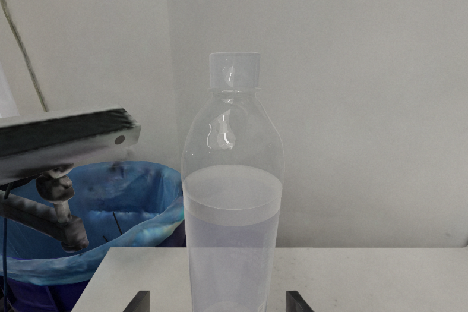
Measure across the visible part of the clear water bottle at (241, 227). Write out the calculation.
Physical size ≈ 6.5 cm
Opposite edges: (185, 227), (277, 227)
Apparent size = 277 - 185 = 92 px
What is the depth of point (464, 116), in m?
0.352
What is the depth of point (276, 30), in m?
0.517
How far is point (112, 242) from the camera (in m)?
0.448
